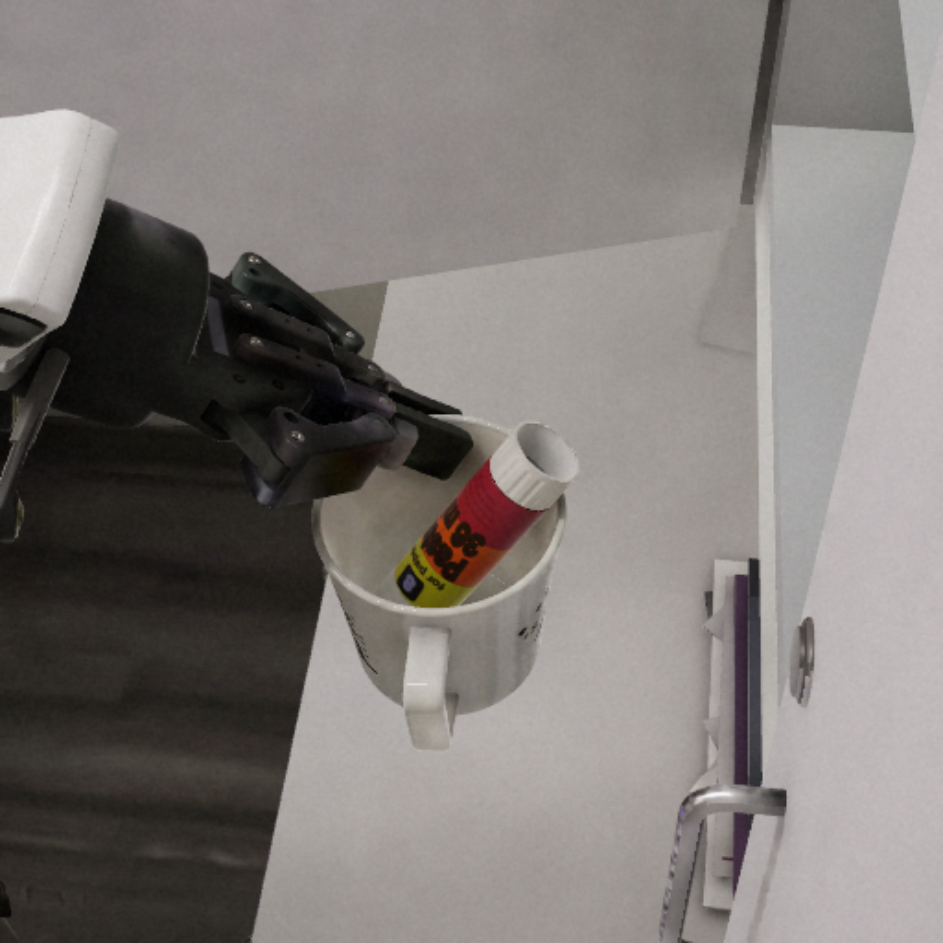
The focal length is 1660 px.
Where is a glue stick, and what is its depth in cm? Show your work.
Pixel: (439, 570)
Opposite edges: (456, 493), (513, 545)
Apparent span = sqrt((513 - 456)^2 + (545 - 493)^2) = 77 px
Real span: about 2.9 cm
Distance = focal length * real span / apparent span = 1660 * 2.9 / 77 = 62.5 cm
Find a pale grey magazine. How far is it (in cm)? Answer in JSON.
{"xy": [728, 702], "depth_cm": 125.2}
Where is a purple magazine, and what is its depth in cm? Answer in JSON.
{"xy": [741, 665], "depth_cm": 126.1}
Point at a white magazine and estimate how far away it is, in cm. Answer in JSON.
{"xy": [713, 623], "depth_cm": 130.8}
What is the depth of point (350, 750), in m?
1.25
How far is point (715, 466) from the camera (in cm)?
143.8
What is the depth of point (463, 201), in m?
0.86
